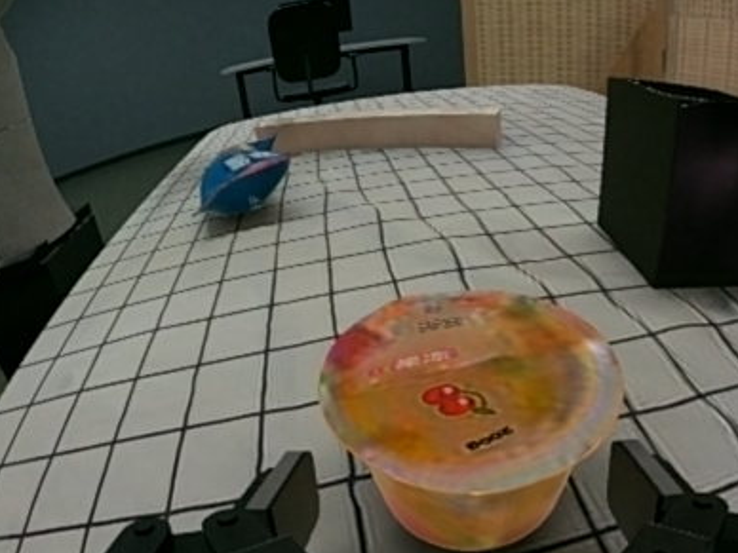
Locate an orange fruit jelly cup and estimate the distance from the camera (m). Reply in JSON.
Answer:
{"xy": [427, 419], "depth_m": 0.129}

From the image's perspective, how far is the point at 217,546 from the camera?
8.9 centimetres

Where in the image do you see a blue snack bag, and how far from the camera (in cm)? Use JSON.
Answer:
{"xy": [248, 168], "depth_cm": 43.1}

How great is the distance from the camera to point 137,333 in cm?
30.5

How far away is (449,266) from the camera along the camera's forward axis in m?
0.314

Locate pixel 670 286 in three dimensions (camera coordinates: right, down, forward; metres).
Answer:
(0.168, 0.000, 0.260)

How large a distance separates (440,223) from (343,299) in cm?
11.6

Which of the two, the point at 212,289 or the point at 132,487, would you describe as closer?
the point at 132,487

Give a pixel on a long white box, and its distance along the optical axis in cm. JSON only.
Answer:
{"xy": [476, 126], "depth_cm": 55.5}

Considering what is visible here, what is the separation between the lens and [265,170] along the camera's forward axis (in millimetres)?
426

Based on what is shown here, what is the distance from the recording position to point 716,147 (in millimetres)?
220

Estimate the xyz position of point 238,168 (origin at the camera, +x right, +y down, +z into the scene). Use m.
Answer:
(-0.112, -0.095, 0.437)

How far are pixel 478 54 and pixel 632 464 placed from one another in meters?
1.316

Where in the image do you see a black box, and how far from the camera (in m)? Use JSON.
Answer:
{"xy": [678, 190], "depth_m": 0.233}

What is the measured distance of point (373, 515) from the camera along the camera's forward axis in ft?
0.537

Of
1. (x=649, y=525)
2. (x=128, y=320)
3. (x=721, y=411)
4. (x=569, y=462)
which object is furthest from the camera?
(x=128, y=320)

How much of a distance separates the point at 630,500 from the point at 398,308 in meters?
0.100

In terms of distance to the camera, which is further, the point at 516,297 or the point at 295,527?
the point at 516,297

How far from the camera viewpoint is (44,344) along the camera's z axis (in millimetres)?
322

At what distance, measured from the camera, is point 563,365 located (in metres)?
0.139

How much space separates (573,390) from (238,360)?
181mm
